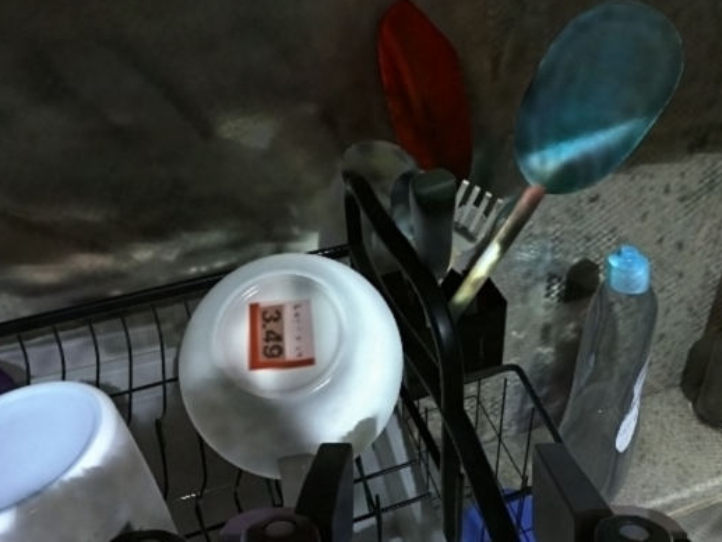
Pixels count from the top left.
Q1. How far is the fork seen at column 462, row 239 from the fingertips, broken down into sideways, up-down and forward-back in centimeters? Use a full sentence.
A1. To bring the fingertips to the fork seen at column 462, row 239, the gripper must move 2.0 cm right, 4.8 cm up and 21.8 cm forward.

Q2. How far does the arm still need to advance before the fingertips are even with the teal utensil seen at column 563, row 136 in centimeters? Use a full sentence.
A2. Along where the gripper points, the separation between its tips and the teal utensil seen at column 563, row 136 is 19.2 cm.

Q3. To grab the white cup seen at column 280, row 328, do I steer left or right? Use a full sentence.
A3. To reach the white cup seen at column 280, row 328, the hand has to go left.

